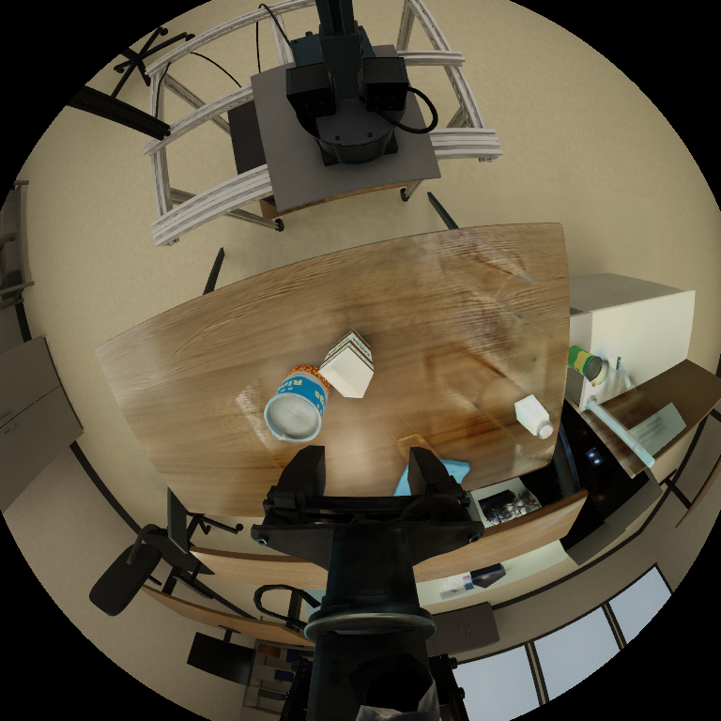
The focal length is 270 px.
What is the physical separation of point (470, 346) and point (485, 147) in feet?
0.904

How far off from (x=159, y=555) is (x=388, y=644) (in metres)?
1.640

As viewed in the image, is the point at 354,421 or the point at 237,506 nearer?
the point at 354,421

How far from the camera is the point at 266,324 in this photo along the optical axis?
33.0 cm

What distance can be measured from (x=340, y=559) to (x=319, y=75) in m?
0.284

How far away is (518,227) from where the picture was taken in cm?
27.7

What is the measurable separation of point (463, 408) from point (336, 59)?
421 mm

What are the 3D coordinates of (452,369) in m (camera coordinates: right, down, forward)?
(0.124, 0.012, 0.350)

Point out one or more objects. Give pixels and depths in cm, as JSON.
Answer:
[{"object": "green can", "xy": [590, 371], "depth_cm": 44.6}, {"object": "white salt shaker", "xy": [529, 417], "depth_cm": 32.8}, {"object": "blue cylindrical container", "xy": [295, 408], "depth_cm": 29.0}]

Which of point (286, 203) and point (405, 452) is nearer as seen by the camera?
point (286, 203)

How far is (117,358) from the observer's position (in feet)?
1.151

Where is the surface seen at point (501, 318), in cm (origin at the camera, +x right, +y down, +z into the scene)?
(18.9, -5.6, 32.3)

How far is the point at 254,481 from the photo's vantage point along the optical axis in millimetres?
436

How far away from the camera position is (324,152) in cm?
23.6

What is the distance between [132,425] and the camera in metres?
0.405

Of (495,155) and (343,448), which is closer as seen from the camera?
(495,155)

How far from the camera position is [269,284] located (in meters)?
0.312

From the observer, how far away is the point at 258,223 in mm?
698
